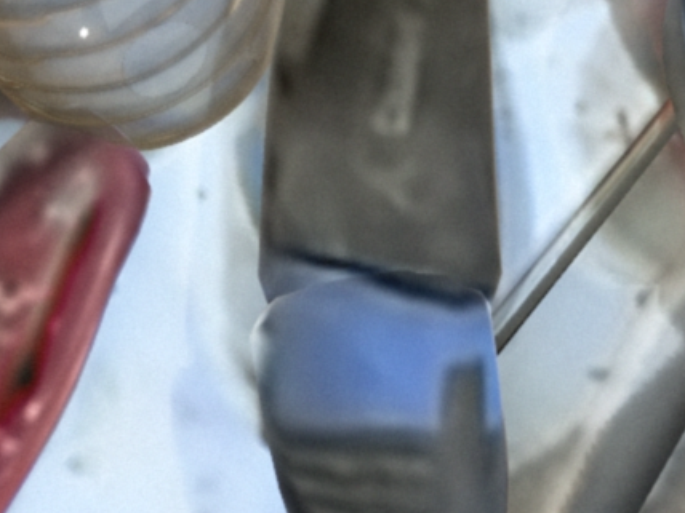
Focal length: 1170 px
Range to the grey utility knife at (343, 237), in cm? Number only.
19.1

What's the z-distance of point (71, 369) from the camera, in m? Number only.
0.206

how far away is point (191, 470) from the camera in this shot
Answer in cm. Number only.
21.2

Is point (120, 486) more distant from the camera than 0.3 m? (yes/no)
No.

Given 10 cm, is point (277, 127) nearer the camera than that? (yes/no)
No.

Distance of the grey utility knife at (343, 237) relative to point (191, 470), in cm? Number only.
5.4

